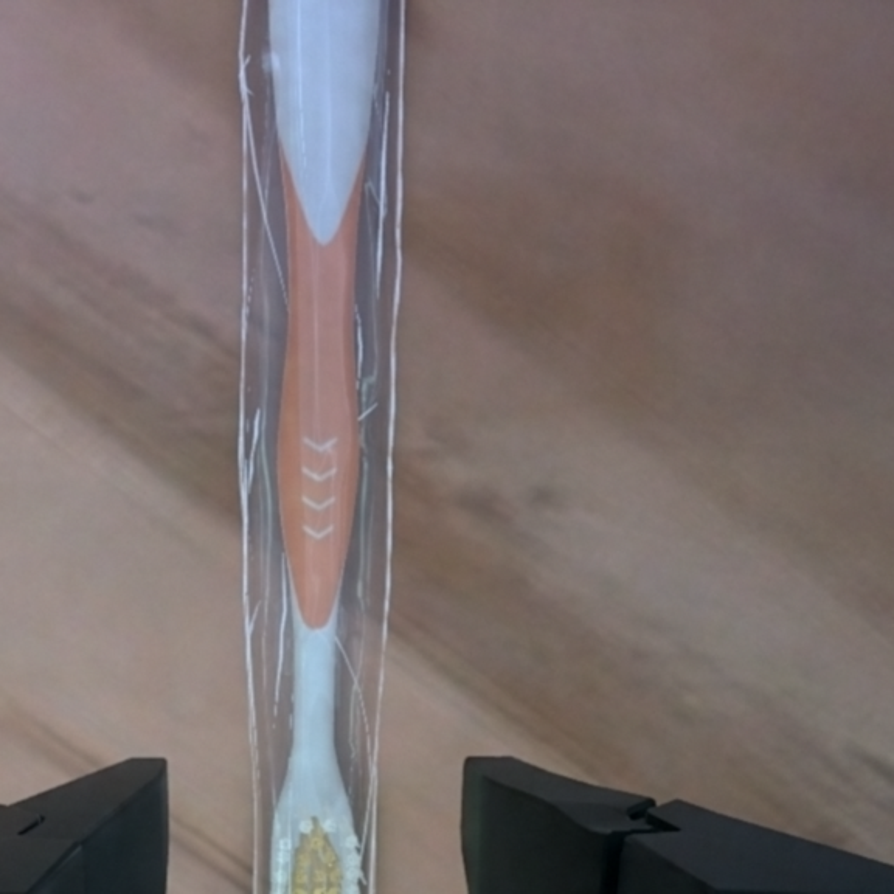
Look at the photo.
Relative to my fingers, the spot at (477, 278) is on my right.
The separation between the fingertips and the spot at (402, 503) measures 7.5 cm.
The left-right offset of the spot at (410, 606) with respect to the end effector is 1.7 cm to the right.
The gripper's remaining advance to be level with the spot at (477, 278) is 7.3 cm.
The axial distance from the jaws to the spot at (410, 606) is 7.3 cm.
